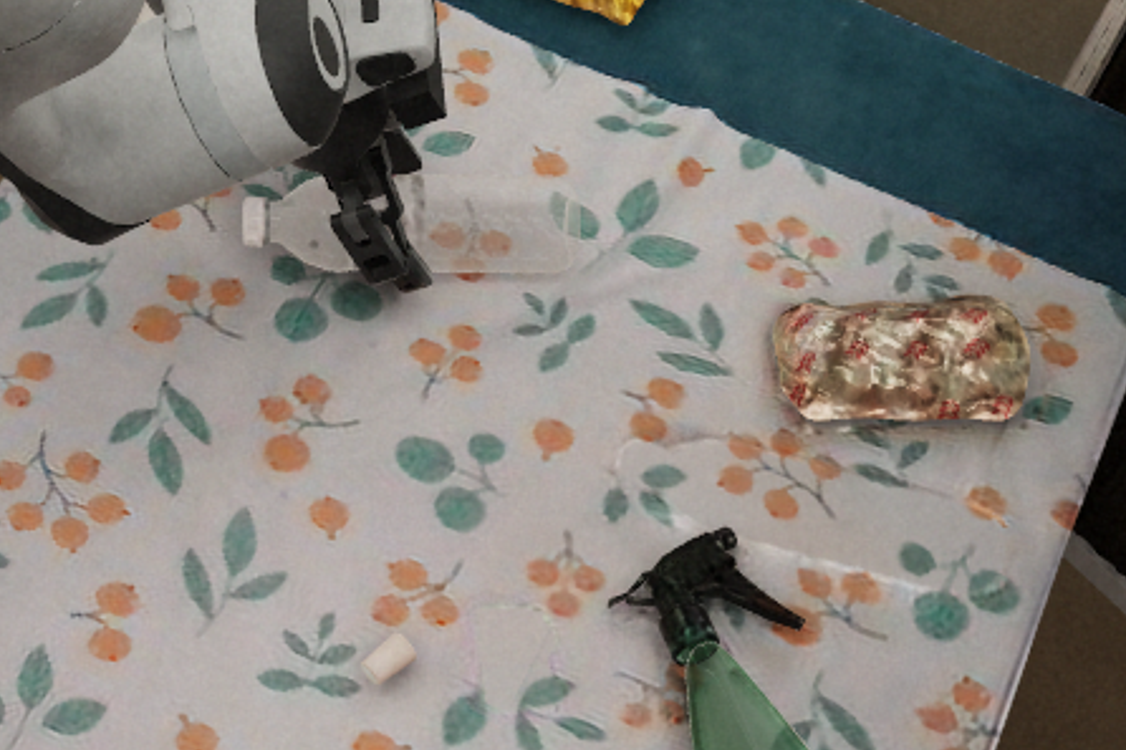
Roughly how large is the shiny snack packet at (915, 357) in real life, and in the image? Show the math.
Actual size ≈ 16.3 cm
Edge pixels: (777, 357), (1029, 357)
Size in pixels = 1029 − 777 = 252 px
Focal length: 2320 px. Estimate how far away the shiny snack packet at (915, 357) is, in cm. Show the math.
Depth = focal length × actual size ÷ size in pixels = 2320 × 16.3 ÷ 252 = 150.1 cm
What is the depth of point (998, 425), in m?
1.477
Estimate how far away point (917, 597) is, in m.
1.398
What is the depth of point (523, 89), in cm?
158.4
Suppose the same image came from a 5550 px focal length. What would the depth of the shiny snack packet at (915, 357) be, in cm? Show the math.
Depth = focal length × actual size ÷ size in pixels = 5550 × 16.3 ÷ 252 = 359.0 cm
